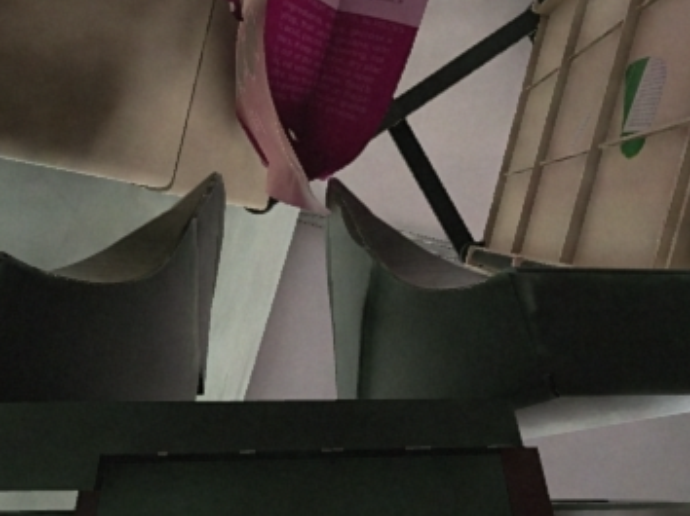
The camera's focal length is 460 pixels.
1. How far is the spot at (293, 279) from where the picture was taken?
95.6 cm
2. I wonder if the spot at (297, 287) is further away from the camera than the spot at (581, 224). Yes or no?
yes
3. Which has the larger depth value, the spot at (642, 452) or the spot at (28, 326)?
the spot at (642, 452)
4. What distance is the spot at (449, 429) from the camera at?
3.3 cm
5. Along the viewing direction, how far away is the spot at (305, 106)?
15.0 cm
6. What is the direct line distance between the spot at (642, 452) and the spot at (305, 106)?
100.6 cm
